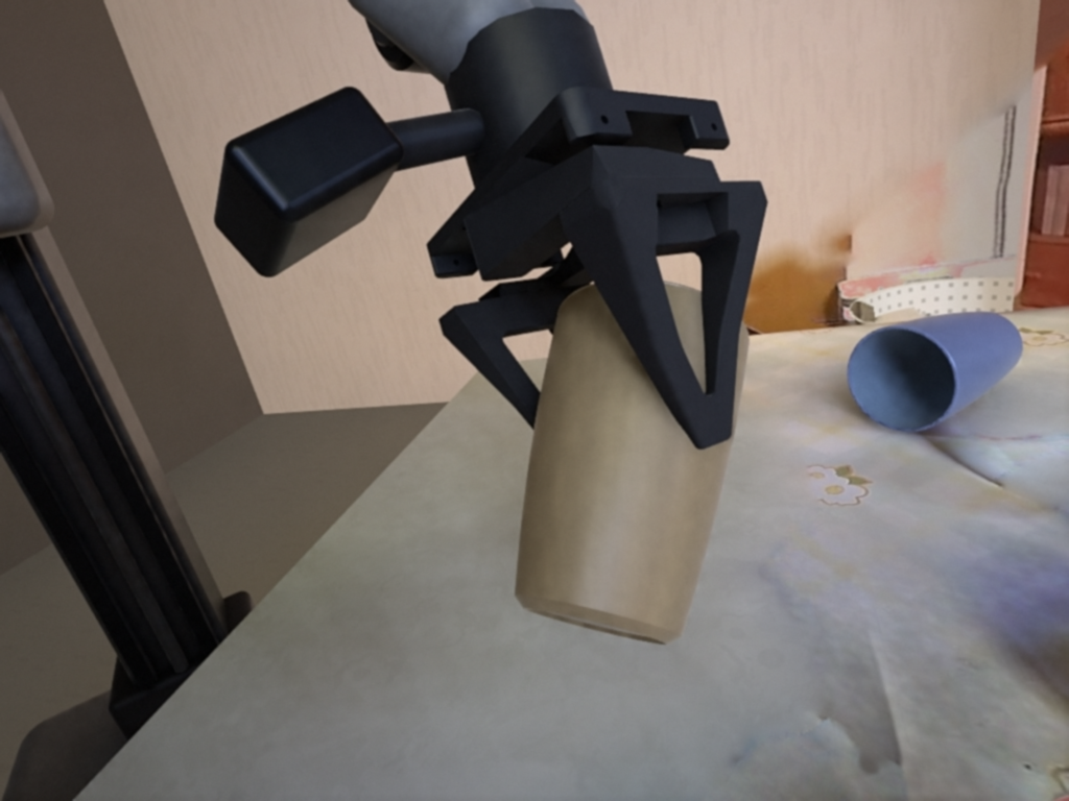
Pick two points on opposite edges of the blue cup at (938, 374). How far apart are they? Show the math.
Actual span ≈ 6.8 cm
Endpoints: (924, 317), (949, 417)
Span in the image = sqrt((949 - 924)^2 + (417 - 317)^2) = 103 px
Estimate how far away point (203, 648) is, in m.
0.689
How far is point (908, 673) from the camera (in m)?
0.230
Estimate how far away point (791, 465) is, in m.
0.382
